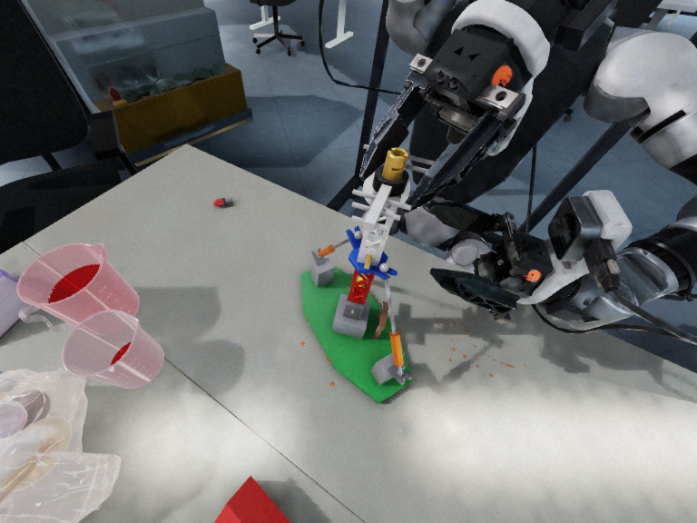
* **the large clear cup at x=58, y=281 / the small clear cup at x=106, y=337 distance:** 12.0 cm.
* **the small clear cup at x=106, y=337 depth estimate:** 31.9 cm.
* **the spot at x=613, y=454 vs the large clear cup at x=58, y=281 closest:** The large clear cup at x=58, y=281.
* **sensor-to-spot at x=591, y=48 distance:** 36.5 cm.
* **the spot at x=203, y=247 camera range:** 48.3 cm.
